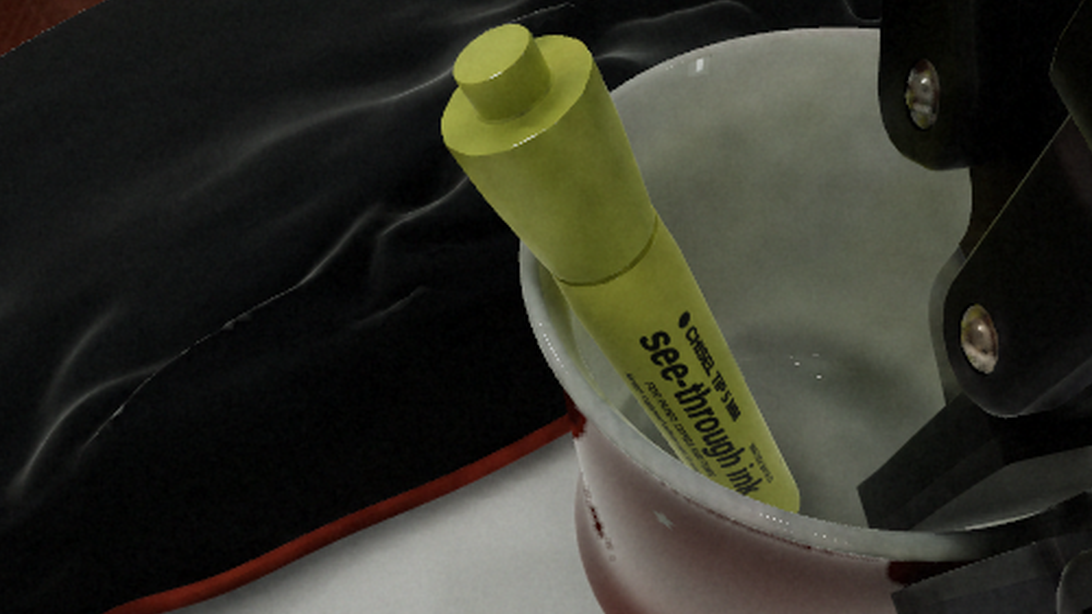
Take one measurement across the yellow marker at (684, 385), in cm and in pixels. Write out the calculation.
Real span ≈ 1.6 cm
Opposite edges: (646, 410), (731, 356)
Span in the image = sqrt((731 - 646)^2 + (410 - 356)^2) = 101 px
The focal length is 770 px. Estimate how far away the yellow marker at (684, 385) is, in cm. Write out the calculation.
Depth = focal length * real span / span in the image = 770 * 1.6 / 101 = 12.2 cm
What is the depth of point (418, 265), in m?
0.224
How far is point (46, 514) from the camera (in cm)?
20.9
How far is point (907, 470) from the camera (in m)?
0.079
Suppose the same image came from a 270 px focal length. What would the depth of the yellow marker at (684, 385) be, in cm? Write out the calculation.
Depth = focal length * real span / span in the image = 270 * 1.6 / 101 = 4.3 cm
